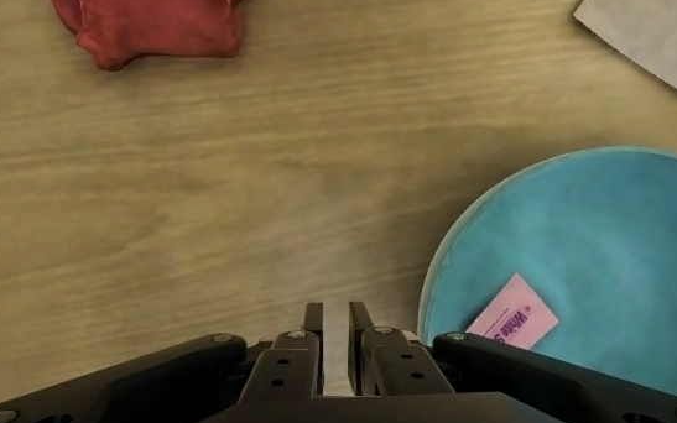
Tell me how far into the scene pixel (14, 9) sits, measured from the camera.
9.3 inches.

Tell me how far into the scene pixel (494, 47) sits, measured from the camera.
9.6 inches.

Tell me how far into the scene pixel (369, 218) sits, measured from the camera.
9.7 inches.

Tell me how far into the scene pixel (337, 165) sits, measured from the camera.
9.6 inches.

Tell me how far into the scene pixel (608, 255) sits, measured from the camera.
9.7 inches.

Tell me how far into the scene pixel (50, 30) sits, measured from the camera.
9.3 inches.

